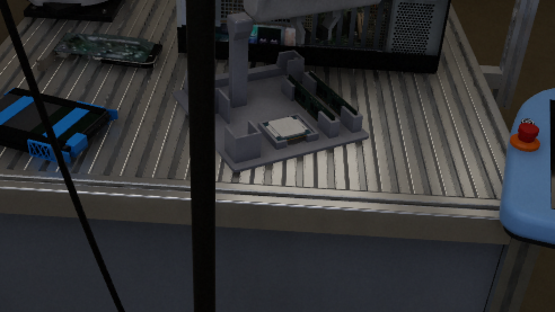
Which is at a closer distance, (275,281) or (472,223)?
(472,223)

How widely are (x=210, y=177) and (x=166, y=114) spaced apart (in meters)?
0.442

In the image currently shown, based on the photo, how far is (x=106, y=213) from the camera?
0.854m

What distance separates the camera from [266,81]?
1084 millimetres

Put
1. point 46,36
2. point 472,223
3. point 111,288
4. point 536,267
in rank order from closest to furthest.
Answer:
point 111,288 → point 472,223 → point 46,36 → point 536,267

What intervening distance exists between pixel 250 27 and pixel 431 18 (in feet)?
1.033

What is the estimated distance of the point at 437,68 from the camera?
112.1 cm

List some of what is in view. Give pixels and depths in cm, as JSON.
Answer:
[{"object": "green graphics card", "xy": [109, 47], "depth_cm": 113.0}, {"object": "silver cpu", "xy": [279, 128], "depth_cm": 94.5}, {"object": "ram stick", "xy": [305, 95], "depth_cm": 100.9}, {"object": "grey parts holder", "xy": [254, 101], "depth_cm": 102.9}]

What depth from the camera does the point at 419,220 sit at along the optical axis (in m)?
0.841

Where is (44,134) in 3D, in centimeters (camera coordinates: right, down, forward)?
(-29.9, -2.7, 89.6)

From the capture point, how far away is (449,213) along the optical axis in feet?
2.750

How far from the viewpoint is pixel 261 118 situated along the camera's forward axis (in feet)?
3.247

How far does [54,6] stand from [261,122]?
51.3 cm

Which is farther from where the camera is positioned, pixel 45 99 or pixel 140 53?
pixel 140 53

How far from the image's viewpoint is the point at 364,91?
1084 millimetres

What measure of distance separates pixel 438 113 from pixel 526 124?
179 mm

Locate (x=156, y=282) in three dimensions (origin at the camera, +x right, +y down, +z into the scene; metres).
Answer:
(-0.163, 0.170, 0.939)

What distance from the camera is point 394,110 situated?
1038 mm
